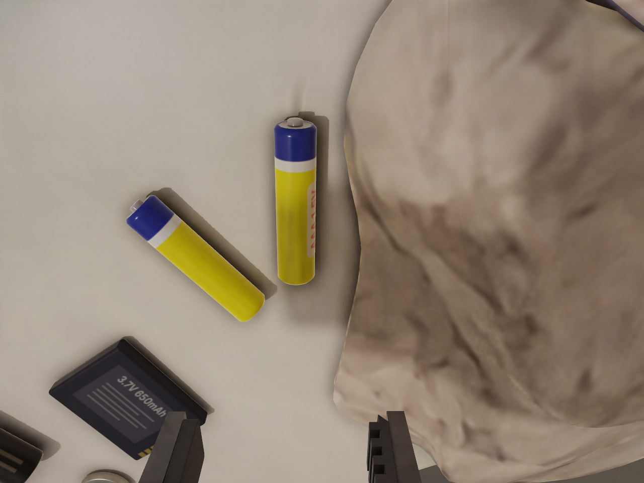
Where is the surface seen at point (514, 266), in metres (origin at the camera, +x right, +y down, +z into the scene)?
(0.040, 0.005, 0.104)

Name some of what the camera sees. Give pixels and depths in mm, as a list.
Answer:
- yellow battery (302,237): 127 mm

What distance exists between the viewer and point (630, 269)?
104 mm

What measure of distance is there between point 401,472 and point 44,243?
115mm

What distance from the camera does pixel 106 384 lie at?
158 millimetres

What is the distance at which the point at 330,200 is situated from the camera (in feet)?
0.437

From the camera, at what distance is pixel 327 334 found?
0.155 m

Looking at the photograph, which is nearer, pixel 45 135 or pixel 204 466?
pixel 45 135

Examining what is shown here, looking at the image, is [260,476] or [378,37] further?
[260,476]

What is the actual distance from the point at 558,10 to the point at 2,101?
0.128 metres

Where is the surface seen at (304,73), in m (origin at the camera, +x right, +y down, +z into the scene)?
(-0.004, -0.040, 0.118)

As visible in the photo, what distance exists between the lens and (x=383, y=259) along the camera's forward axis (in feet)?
0.418

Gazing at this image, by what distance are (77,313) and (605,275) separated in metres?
0.145

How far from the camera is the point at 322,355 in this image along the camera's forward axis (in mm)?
159

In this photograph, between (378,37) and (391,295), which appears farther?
(391,295)

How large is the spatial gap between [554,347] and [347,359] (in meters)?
0.059

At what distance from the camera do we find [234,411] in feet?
0.561

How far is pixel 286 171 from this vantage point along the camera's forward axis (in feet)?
0.390
